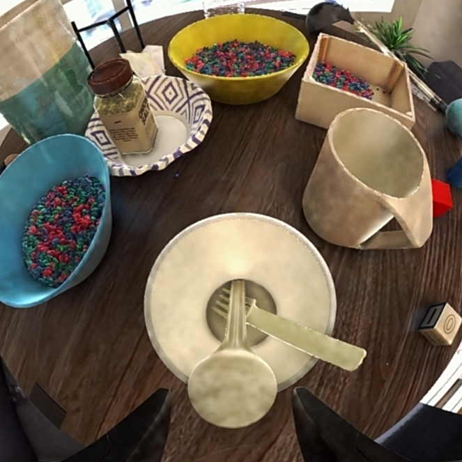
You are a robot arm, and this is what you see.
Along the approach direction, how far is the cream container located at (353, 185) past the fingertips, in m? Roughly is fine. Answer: 0.07 metres more.
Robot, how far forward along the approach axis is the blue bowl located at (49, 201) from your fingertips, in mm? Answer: 178 millimetres.
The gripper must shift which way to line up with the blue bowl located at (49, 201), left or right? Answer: Should be left.
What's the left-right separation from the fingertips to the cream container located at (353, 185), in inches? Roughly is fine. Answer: Estimate: 3 inches to the right.
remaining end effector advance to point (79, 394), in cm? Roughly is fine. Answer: About 9 centimetres.
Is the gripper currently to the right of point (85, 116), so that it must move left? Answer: Yep
